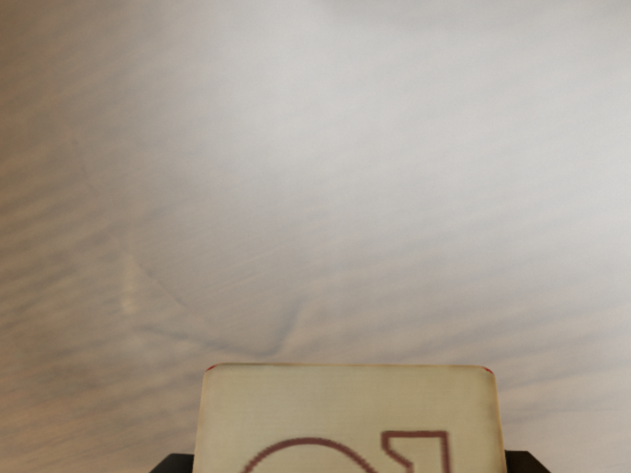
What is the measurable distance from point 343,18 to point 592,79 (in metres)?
0.040

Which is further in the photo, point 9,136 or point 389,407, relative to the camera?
point 9,136

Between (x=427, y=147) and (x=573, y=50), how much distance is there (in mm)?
28

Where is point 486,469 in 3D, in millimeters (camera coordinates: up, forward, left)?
(-22, 82, -16)

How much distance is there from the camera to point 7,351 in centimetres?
19.7

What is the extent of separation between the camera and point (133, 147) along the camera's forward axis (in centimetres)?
15.7

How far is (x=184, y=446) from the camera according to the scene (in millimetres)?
213

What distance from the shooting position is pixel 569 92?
0.461ft

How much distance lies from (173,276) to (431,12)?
7.4cm

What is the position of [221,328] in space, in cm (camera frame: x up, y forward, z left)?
(-1.9, 18.4, 1.9)

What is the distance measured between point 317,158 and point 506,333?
55mm

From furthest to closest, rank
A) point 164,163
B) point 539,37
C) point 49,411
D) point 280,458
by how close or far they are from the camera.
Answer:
point 49,411 > point 164,163 > point 539,37 > point 280,458

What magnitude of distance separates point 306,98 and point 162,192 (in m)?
0.034

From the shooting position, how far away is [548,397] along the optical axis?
0.187 m

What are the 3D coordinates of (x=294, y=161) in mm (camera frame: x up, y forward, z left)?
(13, 155, 4)

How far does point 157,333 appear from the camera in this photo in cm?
18.8

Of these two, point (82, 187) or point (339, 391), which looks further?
point (82, 187)

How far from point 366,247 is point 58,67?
62 mm

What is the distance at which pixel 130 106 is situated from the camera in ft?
0.498

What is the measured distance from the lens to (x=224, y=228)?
6.57 inches

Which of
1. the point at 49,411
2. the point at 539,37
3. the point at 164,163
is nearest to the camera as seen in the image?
the point at 539,37

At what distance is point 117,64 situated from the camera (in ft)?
0.482

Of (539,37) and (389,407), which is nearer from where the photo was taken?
(389,407)
